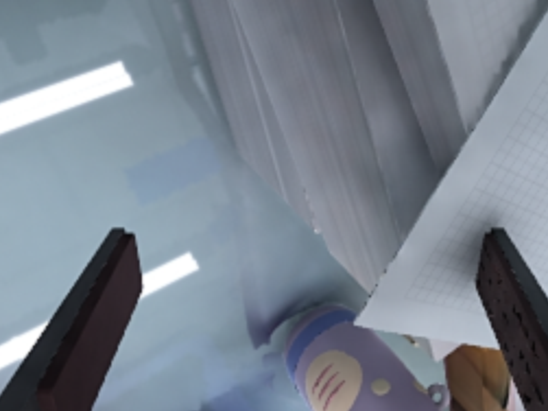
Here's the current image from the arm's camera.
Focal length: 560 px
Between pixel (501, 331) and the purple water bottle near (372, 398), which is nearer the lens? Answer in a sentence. Measured from the camera, the closer of the purple water bottle near (372, 398) and pixel (501, 331) is pixel (501, 331).
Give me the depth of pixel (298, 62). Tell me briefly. Pixel (298, 62) is at a depth of 170 millimetres.
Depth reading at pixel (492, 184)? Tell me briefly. The range from the camera to pixel (492, 184) is 142 millimetres.
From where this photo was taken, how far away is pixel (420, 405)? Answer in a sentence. From where the picture was taken, pixel (420, 405) is about 352 millimetres away.
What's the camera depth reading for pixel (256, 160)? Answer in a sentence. Relative to the camera, pixel (256, 160) sits at a depth of 311 millimetres.
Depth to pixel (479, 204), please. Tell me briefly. The picture puts pixel (479, 204) at a depth of 144 millimetres.
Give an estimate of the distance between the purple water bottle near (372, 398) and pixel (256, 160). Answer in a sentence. The vector from the purple water bottle near (372, 398) to pixel (256, 160) has a length of 170 millimetres.
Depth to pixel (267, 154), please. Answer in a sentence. The estimated depth of pixel (267, 154) from the camera is 283 millimetres.
